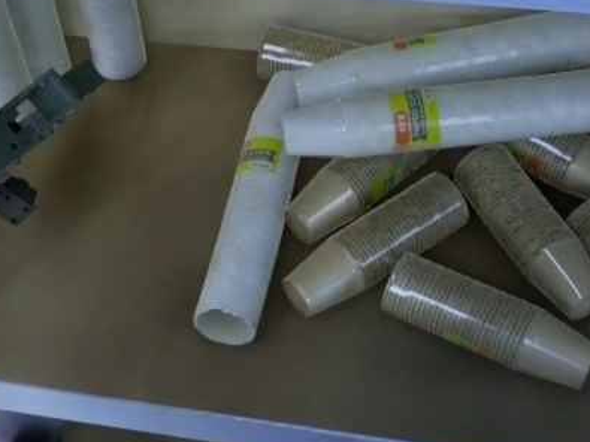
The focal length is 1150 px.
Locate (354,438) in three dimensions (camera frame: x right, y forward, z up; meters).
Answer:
(0.046, 0.896, -0.167)

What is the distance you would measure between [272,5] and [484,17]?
0.20m

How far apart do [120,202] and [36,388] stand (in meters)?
0.20

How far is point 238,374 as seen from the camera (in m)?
0.93

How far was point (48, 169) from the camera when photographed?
106.4 centimetres

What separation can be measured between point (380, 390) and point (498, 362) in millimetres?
97

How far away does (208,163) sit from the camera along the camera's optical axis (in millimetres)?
1062

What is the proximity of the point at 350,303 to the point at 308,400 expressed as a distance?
97mm

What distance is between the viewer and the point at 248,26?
1.12 m

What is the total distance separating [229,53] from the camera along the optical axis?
1147 mm

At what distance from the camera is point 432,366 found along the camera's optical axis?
3.047 feet

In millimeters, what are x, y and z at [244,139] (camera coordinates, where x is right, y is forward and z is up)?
(-48, 1078, 76)

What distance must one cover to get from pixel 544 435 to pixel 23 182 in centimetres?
43.4

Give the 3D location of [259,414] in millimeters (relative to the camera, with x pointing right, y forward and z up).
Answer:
(-28, 907, -151)

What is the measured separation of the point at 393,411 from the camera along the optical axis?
2.972 ft

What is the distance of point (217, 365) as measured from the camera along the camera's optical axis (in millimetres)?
935

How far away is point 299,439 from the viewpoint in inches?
36.03
